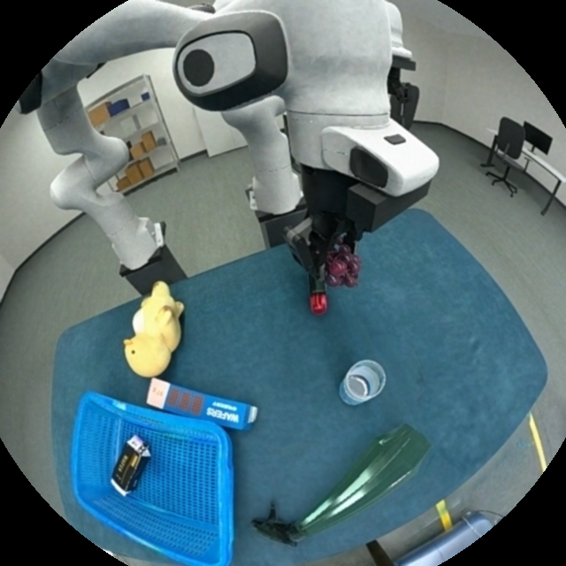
Operator: Is the blue basket at 197,430 less than 11 centimetres from the camera?
Robot: No.
Operator: Is the clear plastic jar at 355,393 less than 10 centimetres from the camera?
Robot: No.
Operator: Is the grapes at 353,263 less than 60 centimetres from the camera?
Robot: Yes.
Operator: Is the yellow plush toy at 161,324 less than 27 centimetres from the camera?
Robot: No.
Operator: Is pixel 275,110 less than 30 centimetres from the camera?
Robot: No.
Operator: Is the green spray bottle at 405,452 less than 9.5 centimetres from the camera?
Robot: No.
Operator: is the blue wafer box at 186,408 further away than 80 centimetres from cam
Robot: No.
